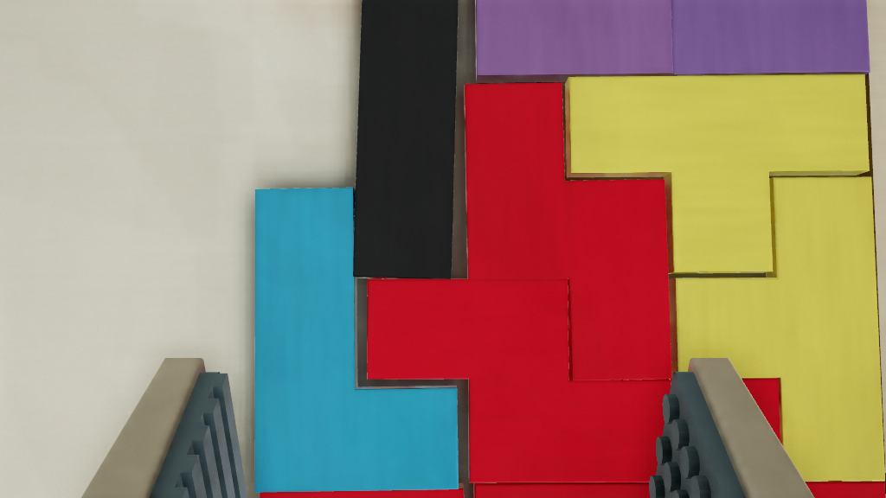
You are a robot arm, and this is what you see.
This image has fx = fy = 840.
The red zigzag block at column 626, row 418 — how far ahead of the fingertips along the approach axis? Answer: 1.9 cm
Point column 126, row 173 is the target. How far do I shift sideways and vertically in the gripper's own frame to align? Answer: left 5.0 cm, up 1.2 cm
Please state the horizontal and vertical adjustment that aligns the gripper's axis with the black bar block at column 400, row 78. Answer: left 0.7 cm, up 2.6 cm
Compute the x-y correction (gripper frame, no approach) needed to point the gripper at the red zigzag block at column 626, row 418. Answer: right 2.6 cm, down 1.6 cm
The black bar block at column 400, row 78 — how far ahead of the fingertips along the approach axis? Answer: 4.8 cm
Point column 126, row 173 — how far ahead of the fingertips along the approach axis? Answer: 4.4 cm
